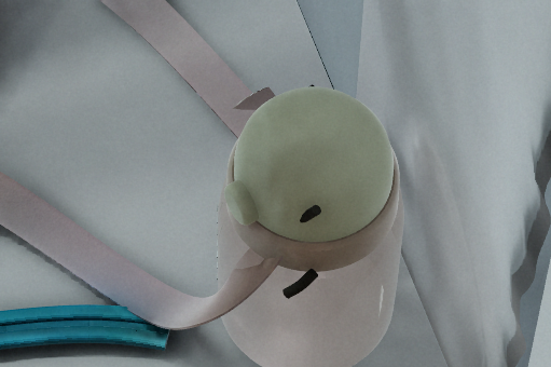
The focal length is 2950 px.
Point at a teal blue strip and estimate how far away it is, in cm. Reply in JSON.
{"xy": [17, 321], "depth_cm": 154.8}
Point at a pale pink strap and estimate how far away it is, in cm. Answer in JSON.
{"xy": [50, 235], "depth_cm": 157.6}
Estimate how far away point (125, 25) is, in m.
1.650
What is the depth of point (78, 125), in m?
1.617
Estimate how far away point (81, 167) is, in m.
1.605
